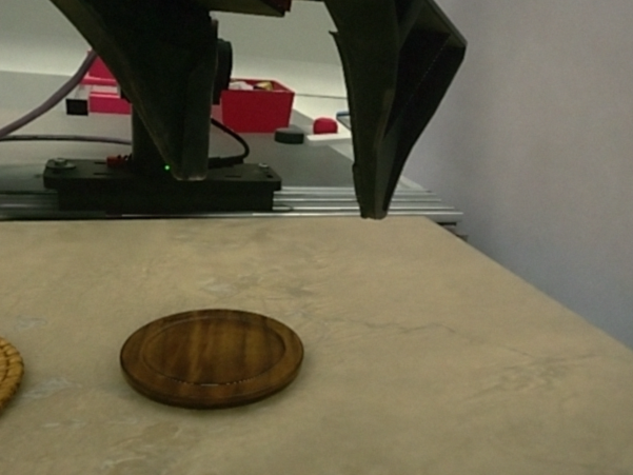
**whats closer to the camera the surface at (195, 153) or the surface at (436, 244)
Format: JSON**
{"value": "surface at (195, 153)"}

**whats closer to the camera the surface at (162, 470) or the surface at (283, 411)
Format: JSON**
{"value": "surface at (162, 470)"}

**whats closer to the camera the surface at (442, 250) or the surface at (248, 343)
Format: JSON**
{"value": "surface at (248, 343)"}

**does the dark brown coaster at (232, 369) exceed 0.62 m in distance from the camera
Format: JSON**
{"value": false}

